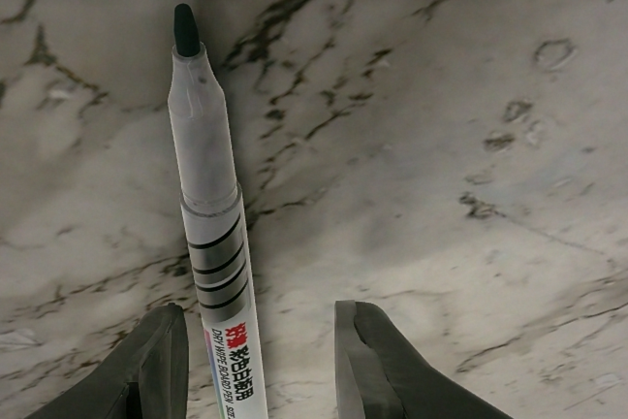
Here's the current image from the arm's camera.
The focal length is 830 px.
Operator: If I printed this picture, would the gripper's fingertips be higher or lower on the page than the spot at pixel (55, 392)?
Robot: Higher.
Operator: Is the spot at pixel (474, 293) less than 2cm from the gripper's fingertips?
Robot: Nope.
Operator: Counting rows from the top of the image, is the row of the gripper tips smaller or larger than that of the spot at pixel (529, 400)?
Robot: Smaller.
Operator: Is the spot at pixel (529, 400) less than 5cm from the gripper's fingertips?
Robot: Nope.
